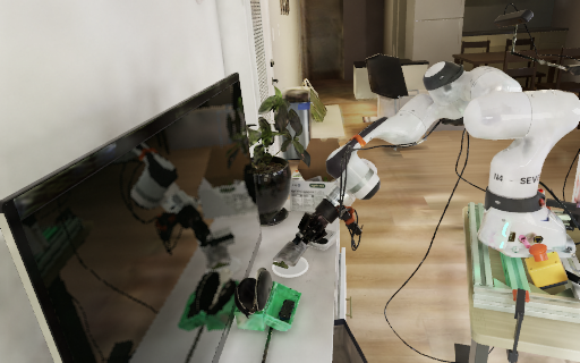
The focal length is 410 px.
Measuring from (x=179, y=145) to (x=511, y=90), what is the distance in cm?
83.3

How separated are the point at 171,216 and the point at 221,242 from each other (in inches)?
11.29

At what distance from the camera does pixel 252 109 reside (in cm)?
210.5

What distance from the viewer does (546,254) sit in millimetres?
956

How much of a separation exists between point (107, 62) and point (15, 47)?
0.288 m

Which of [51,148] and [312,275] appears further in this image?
[312,275]

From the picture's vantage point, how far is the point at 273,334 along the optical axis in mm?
1072

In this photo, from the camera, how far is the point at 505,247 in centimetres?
104.1

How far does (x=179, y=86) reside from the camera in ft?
4.673

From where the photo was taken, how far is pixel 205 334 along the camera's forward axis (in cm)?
87.9

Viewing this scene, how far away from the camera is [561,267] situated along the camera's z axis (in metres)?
0.929

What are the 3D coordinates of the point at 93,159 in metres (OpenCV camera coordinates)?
(-0.249, -0.028, 0.522)

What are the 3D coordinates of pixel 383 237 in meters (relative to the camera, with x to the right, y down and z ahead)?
(0.606, 0.363, 2.671)

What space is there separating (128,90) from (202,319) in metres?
0.606

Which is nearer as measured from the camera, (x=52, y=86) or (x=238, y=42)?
(x=52, y=86)

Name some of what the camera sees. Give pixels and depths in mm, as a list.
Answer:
- sachet (297, 251): 1301 mm
- plant (279, 186): 1539 mm
- black case (245, 294): 1132 mm
- television (116, 241): 568 mm

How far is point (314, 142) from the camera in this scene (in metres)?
1.746

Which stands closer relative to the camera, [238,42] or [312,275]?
[312,275]
